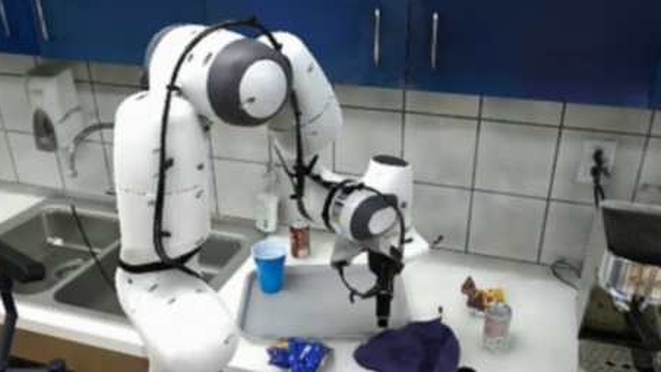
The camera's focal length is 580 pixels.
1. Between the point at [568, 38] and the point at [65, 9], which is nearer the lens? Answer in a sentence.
Between the point at [65, 9] and the point at [568, 38], the one more in the foreground is the point at [568, 38].
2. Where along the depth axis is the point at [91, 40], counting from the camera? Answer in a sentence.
In this image, the depth of the point at [91, 40] is roughly 53.1 inches.
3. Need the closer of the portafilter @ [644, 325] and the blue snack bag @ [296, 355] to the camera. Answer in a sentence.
Between the portafilter @ [644, 325] and the blue snack bag @ [296, 355], the lens is nearest to the portafilter.
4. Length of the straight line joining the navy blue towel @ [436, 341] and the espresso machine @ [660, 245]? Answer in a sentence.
The actual distance between the navy blue towel @ [436, 341] and the espresso machine @ [660, 245] is close to 19.1 inches.
